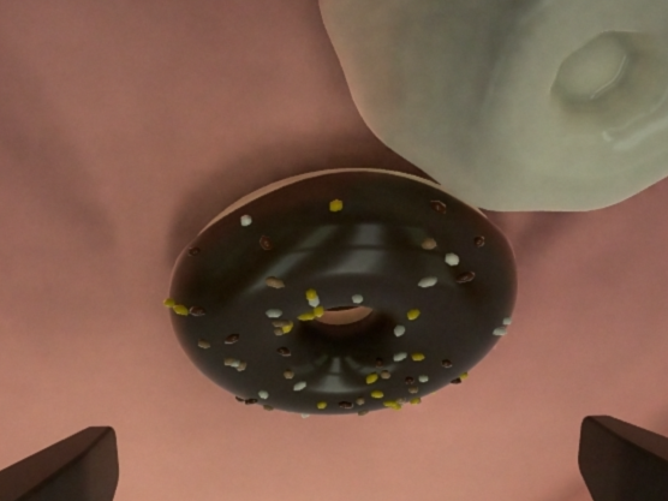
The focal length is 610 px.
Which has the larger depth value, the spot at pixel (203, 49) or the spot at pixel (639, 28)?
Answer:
the spot at pixel (203, 49)
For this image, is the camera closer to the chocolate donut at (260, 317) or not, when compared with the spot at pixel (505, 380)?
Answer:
yes
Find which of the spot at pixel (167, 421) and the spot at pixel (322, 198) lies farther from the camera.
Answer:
the spot at pixel (167, 421)
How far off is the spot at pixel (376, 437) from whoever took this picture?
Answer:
0.188 m
